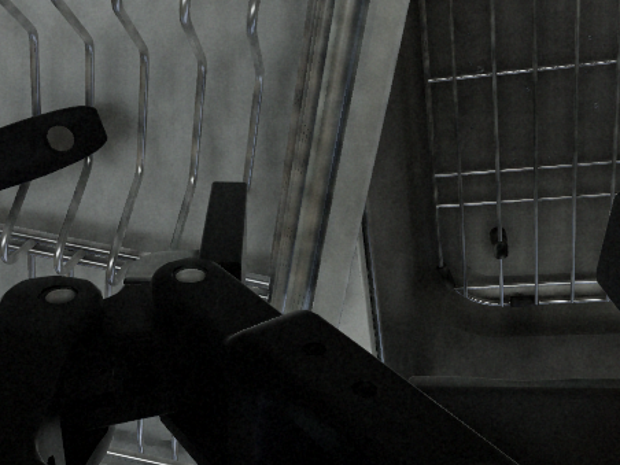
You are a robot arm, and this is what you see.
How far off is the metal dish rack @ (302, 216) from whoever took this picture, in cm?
21.7 cm
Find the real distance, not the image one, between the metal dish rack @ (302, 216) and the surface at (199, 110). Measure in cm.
11.3 cm
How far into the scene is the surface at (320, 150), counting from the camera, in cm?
20.5 cm
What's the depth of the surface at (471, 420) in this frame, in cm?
9.1 cm
